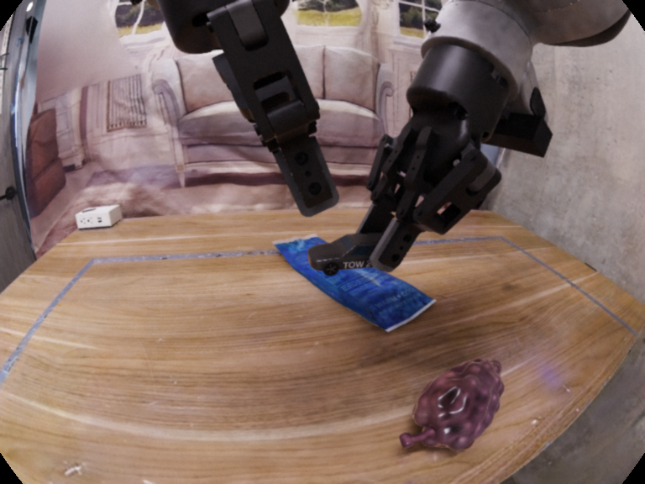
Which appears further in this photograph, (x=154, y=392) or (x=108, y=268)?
(x=108, y=268)

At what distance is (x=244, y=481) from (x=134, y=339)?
223mm

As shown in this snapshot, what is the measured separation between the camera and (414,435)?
15.1 cm

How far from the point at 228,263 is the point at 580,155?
1005 mm

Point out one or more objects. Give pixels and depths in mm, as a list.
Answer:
- purple toy grapes (449, 399): 163 mm
- white box (99, 213): 553 mm
- grey toy car (322, 259): 188 mm

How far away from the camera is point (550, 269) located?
479 mm

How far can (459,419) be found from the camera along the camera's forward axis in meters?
0.149

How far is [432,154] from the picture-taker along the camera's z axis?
16.2cm

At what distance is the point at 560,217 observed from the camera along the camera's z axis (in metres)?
0.613

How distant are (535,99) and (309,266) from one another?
1.242 feet

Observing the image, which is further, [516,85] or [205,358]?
[205,358]

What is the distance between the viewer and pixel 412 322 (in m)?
0.335

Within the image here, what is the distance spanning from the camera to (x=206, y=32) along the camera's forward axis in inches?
4.16

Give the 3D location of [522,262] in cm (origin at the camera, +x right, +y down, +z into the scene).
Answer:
(47.9, 4.9, 50.8)

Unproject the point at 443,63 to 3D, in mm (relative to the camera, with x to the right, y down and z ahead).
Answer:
(83, -122, 140)

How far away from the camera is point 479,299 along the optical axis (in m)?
0.380

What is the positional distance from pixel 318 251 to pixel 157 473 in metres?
0.235
